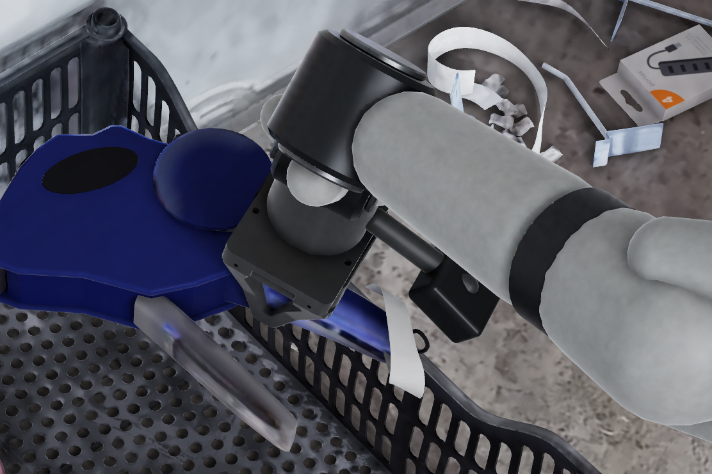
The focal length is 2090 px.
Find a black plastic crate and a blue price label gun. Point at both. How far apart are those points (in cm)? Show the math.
Black plastic crate: at (99, 48), depth ≈ 139.3 cm
Blue price label gun: at (129, 223), depth ≈ 119.9 cm
Difference in the image plane ≈ 11.8 cm
Depth difference = 139.3 − 119.9 = 19.4 cm
Straight-line distance = √(difference in the image plane² + depth difference²) = √(11.8² + 19.4²) = 22.7 cm
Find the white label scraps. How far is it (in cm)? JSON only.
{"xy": [518, 128], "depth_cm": 160.8}
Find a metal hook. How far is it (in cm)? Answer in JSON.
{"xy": [620, 144], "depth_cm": 159.1}
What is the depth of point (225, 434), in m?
1.41
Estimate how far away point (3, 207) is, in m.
1.20
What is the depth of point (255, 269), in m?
1.11
